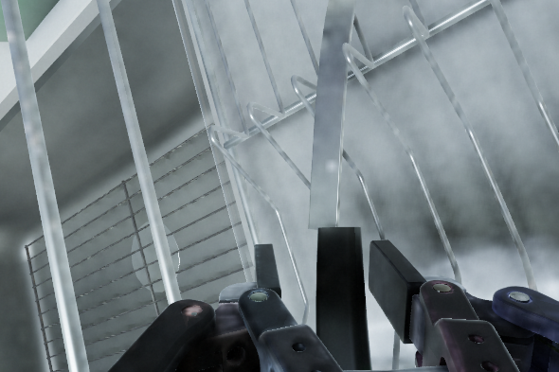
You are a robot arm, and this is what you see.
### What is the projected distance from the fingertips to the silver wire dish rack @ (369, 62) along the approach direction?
27 mm.

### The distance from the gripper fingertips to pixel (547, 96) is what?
115 mm.

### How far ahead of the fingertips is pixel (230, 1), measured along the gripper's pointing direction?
134 mm.

